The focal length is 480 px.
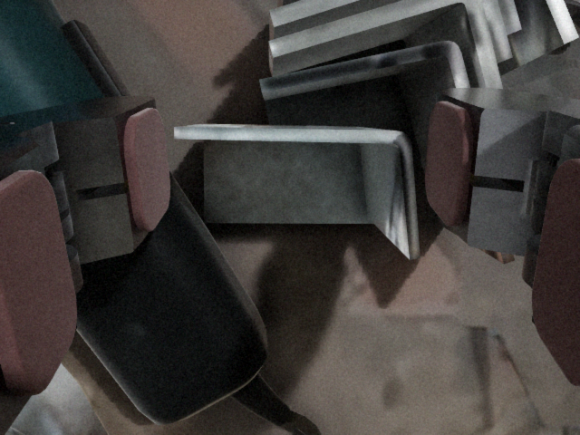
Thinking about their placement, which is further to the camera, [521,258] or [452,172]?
[521,258]

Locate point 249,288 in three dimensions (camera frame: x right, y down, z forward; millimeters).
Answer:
(-19, 34, 232)

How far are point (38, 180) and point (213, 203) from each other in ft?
0.481

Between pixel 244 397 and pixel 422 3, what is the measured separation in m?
0.162

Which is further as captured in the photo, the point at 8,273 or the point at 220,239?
the point at 220,239

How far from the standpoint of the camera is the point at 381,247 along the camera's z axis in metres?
0.230

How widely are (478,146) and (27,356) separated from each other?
9.5 cm

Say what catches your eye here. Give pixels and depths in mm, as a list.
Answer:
- power tool cable (298,420): 219 mm
- steel angle bracket (319,180): 217 mm

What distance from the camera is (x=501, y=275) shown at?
23.0 cm

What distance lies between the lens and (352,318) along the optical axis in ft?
0.763

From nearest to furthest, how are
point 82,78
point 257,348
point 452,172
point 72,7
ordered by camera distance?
point 452,172 → point 82,78 → point 257,348 → point 72,7

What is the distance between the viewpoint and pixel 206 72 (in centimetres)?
22.5

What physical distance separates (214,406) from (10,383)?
7.38 inches

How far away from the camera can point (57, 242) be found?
76mm

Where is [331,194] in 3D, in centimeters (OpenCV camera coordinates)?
(1.9, -1.0, 21.8)

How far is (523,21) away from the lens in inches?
6.63

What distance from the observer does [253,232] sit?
23.0 centimetres

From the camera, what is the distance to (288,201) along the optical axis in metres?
0.218
